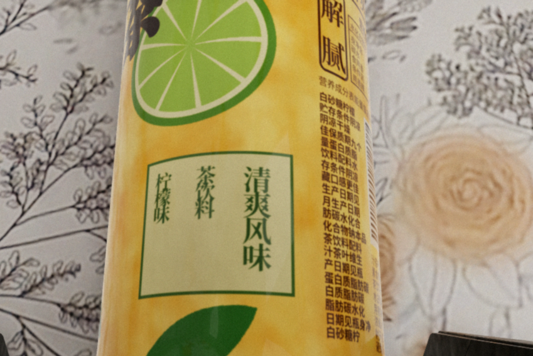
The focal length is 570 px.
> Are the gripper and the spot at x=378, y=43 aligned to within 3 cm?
No.
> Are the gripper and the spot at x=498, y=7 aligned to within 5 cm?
No.
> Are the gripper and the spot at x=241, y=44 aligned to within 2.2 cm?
No.
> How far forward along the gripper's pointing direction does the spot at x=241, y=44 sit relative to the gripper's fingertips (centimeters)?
Around 2.4 cm.
